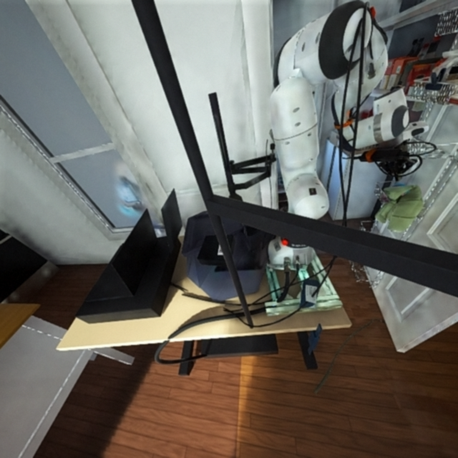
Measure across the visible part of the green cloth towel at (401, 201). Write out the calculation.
True span ≈ 24.1 cm
Edge pixels: (392, 231), (407, 185)
Apparent span = √((407 − 392)² + (231 − 185)²) = 48 px
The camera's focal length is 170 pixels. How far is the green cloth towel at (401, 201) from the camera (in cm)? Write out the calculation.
Depth = focal length × true span ÷ apparent span = 170 × 24.1 ÷ 48 = 85.4 cm
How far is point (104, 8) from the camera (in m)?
0.756
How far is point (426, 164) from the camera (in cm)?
82.9
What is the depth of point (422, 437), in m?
0.824
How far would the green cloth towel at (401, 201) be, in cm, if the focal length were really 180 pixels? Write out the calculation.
Depth = focal length × true span ÷ apparent span = 180 × 24.1 ÷ 48 = 90.4 cm
